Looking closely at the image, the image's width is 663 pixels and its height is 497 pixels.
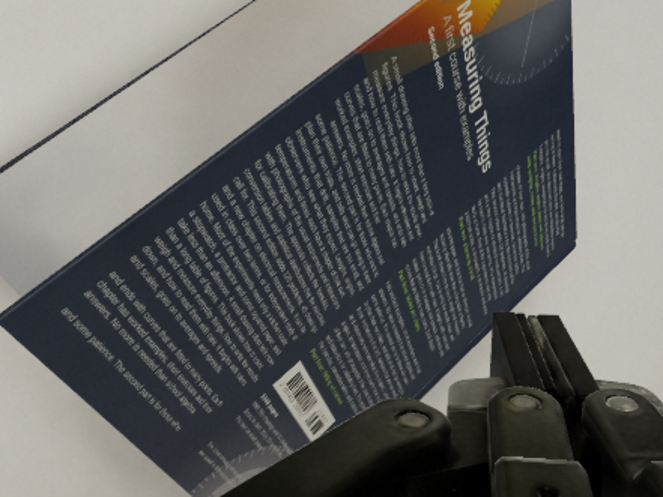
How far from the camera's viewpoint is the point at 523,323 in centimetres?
15.4

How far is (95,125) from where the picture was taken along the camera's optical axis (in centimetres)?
32.4

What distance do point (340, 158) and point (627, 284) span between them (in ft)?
1.026

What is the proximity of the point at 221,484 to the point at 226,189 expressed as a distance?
136 mm

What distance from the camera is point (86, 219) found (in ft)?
1.065

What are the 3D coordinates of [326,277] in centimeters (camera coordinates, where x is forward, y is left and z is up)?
(28.8, 0.1, -1.1)

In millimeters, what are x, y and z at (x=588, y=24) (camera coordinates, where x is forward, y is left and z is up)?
(472, -163, 142)

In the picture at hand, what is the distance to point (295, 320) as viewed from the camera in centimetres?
28.8

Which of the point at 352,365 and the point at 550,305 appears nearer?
the point at 352,365

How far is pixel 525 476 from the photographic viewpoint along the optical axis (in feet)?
0.302

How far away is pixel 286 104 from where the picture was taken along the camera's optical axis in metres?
0.234

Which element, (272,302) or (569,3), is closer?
(272,302)

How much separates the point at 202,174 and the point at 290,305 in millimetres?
73

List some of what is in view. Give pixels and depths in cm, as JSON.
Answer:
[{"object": "book", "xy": [421, 203], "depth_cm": 30.4}]

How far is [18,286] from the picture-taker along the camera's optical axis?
1.038ft

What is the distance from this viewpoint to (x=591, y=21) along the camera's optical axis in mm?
473

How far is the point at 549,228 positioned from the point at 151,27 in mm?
220

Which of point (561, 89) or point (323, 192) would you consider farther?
point (561, 89)
